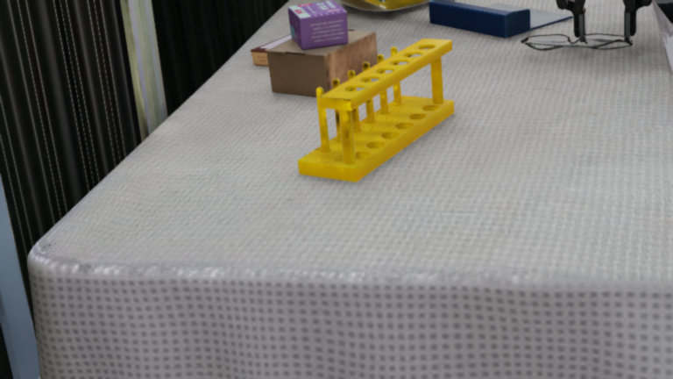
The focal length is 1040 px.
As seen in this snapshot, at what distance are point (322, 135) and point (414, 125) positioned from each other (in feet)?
0.37

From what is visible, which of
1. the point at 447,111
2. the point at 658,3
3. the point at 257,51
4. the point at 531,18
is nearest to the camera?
the point at 447,111

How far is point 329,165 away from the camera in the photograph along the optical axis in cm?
100.6

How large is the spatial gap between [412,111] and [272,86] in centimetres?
23.3

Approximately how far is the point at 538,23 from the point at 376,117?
457mm

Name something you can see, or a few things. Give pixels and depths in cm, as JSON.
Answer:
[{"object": "yellow test tube rack", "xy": [339, 153], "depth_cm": 103.1}, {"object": "eyeglasses", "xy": [591, 37], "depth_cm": 129.2}, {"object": "open tray", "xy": [498, 26], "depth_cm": 143.3}]

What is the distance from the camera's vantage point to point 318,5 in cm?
129.0

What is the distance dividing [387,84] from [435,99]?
0.454 ft

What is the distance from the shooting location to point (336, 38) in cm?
125.9

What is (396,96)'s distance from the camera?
1.15 meters

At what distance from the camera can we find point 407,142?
1.07m

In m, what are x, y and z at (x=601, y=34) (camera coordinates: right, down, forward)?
(0.322, -0.188, 1.266)

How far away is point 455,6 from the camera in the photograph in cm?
149.4

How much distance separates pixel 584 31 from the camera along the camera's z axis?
4.222 feet

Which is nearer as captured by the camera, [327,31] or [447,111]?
[447,111]

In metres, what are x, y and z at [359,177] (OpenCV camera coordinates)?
(0.022, -0.011, 1.000)

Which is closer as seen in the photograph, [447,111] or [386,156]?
[386,156]

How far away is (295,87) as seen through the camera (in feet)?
4.17
